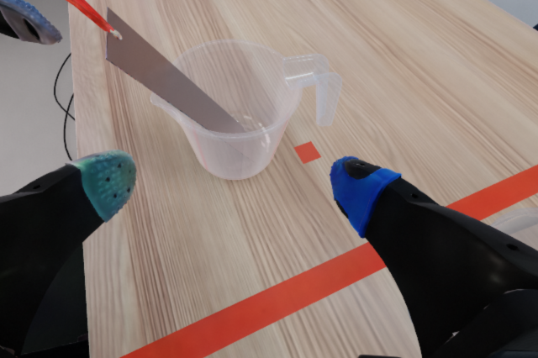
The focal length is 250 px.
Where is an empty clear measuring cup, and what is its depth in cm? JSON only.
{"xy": [243, 81], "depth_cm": 22.1}
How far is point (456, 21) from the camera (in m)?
0.355
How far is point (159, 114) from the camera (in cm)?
26.5
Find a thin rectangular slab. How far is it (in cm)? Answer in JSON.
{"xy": [193, 103], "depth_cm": 16.9}
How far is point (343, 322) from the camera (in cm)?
17.2
